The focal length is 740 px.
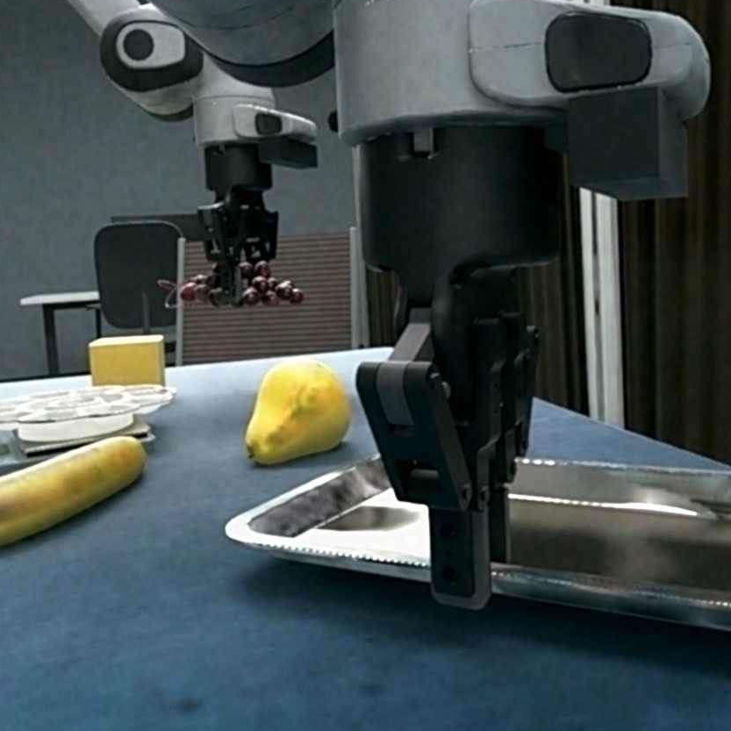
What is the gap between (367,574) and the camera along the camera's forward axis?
14.09 inches

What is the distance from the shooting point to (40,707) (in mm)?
271

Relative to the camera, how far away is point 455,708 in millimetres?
251

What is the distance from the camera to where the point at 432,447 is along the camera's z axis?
238 mm

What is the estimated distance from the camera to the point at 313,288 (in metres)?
1.881

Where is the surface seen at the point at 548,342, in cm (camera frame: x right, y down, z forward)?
(22.0, -2.8, 89.0)

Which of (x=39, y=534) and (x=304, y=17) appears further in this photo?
(x=39, y=534)

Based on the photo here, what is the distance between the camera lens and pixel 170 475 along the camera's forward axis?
0.547 m

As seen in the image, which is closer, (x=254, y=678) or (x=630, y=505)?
(x=254, y=678)

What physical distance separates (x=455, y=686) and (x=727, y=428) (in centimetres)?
50.4

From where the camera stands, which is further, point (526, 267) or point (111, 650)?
point (526, 267)

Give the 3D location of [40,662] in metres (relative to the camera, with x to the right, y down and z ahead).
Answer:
(-0.125, 0.114, 0.301)

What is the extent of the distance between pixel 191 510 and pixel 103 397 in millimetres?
257

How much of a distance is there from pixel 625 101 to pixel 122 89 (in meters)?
0.706

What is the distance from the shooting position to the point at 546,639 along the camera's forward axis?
28.9cm

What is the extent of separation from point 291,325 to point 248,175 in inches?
43.17

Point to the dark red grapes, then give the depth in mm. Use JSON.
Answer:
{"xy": [273, 293], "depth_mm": 842}

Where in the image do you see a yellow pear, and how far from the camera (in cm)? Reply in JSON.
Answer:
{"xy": [278, 426], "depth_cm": 55.1}

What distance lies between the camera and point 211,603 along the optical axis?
34.0 centimetres

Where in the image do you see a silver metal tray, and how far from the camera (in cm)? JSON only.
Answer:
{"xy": [716, 548], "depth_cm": 34.2}
